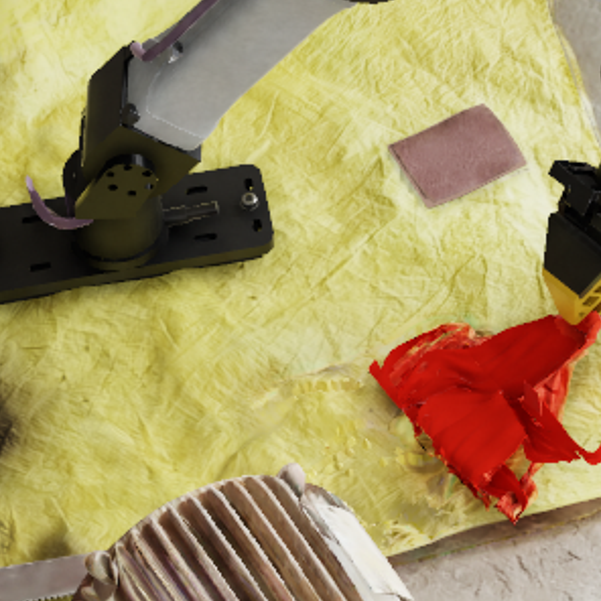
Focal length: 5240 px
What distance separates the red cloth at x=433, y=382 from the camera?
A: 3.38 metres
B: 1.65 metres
A
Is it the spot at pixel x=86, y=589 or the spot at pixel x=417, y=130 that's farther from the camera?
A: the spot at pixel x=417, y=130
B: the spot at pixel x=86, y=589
A
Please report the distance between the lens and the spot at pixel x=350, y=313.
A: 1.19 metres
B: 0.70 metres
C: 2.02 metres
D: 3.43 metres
D
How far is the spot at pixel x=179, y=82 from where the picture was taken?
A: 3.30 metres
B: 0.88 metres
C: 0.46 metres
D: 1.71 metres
A
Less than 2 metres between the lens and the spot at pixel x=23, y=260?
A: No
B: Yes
A
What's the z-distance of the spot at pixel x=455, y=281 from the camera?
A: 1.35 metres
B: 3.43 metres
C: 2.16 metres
B
